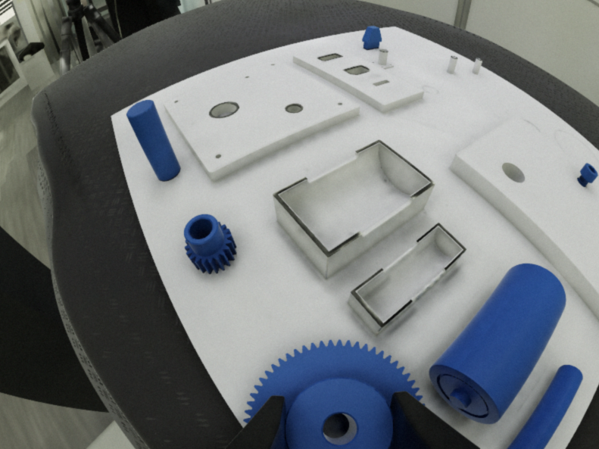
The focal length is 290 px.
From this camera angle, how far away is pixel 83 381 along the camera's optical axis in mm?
299

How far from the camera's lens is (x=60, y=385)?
261 millimetres

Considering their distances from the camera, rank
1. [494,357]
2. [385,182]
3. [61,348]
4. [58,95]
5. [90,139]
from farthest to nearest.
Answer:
[58,95] > [61,348] > [90,139] > [385,182] > [494,357]

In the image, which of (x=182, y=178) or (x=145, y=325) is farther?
(x=182, y=178)

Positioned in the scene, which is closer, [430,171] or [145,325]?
[145,325]

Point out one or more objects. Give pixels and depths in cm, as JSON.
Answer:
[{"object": "blue peg", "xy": [143, 110], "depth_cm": 12.4}, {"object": "large blue gear", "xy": [301, 376], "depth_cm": 8.9}, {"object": "light stand", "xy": [79, 10], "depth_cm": 40.7}, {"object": "large blue cylinder", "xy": [493, 334], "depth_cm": 7.4}, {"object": "thin blue rod", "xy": [523, 448], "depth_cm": 6.1}]

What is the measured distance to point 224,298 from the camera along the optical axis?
0.389 ft

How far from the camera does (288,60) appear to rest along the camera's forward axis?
255 mm

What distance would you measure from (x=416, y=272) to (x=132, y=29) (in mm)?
1897

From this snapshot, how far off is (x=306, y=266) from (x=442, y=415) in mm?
85

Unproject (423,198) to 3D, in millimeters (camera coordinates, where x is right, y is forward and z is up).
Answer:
(59, 129, 13)

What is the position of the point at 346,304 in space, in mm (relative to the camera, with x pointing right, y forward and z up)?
(19, 115, -33)

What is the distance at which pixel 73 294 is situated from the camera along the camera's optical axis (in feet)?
0.41

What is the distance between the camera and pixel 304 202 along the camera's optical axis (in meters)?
0.14

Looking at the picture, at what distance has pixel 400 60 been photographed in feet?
0.84

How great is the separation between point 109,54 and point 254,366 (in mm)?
558

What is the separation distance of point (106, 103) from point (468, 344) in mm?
365

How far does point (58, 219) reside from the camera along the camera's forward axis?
0.18 metres
